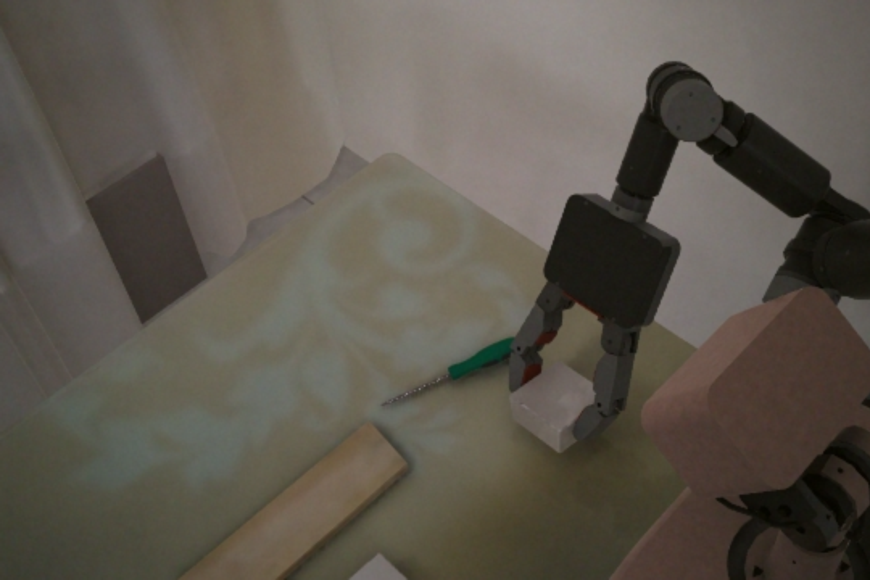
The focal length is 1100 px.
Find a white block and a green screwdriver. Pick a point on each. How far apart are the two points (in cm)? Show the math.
White block: pixel (558, 397), depth ~ 134.8 cm
Green screwdriver: pixel (501, 348), depth ~ 145.8 cm
Gap across the image ~ 8.8 cm
Depth gap = 145.8 - 134.8 = 11.0 cm
Straight-line distance = sqrt(gap across the image**2 + depth gap**2) = sqrt(8.8**2 + 11.0**2) = 14.1 cm
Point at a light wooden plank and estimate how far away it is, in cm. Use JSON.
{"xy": [329, 498], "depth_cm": 133.4}
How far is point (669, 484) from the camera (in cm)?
135.7
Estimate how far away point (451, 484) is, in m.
1.363
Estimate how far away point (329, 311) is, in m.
1.540
